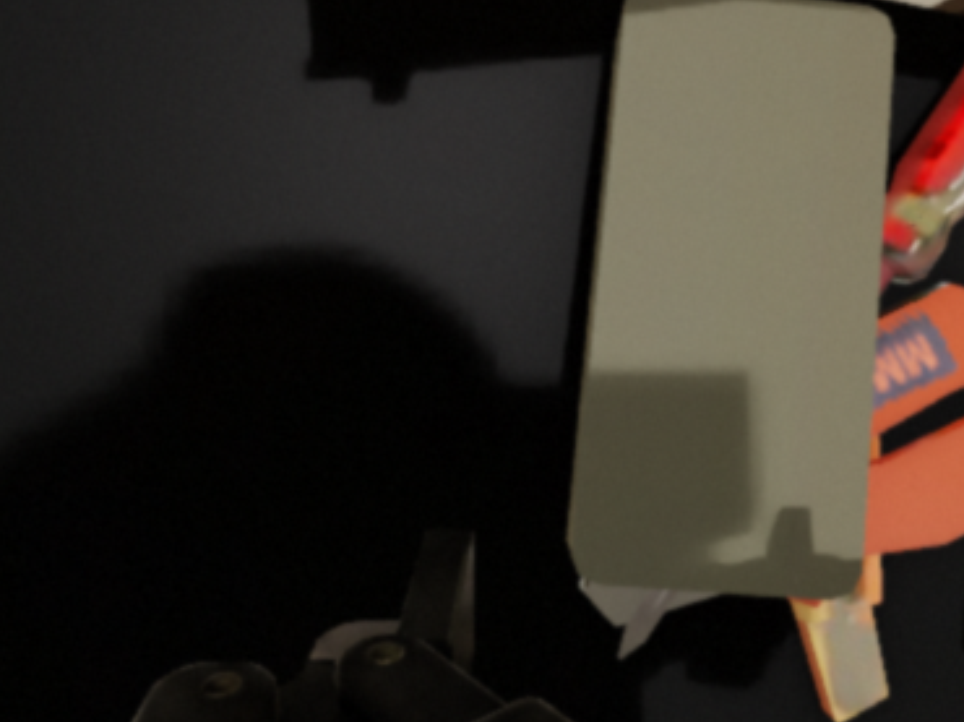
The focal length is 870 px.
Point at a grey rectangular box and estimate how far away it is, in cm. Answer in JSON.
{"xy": [780, 407], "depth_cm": 23.4}
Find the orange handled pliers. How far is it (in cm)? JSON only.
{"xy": [949, 488], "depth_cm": 27.2}
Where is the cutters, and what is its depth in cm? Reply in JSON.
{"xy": [840, 658], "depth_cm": 28.4}
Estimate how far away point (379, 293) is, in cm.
27.5
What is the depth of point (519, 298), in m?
0.28
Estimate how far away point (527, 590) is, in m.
0.28
